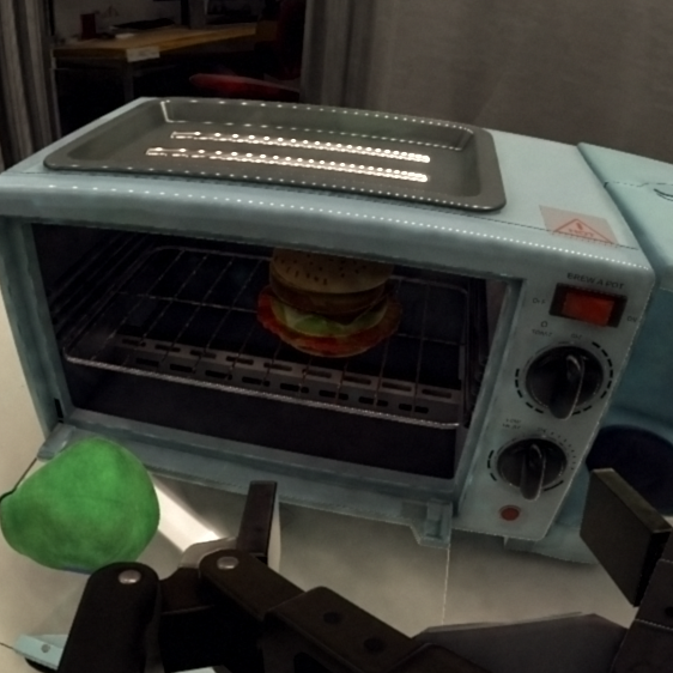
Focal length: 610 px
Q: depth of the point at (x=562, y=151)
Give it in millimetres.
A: 354 mm, roughly.
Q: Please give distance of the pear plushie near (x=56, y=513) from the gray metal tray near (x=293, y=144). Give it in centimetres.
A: I'd say 23.7 cm.
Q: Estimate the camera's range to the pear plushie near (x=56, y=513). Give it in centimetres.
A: 23.7 cm or so.
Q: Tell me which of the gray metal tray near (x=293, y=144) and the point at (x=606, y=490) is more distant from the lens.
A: The gray metal tray near (x=293, y=144).
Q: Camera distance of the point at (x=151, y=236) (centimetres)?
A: Close to 44.0 cm.
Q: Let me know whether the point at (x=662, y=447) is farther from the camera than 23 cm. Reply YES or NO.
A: YES.
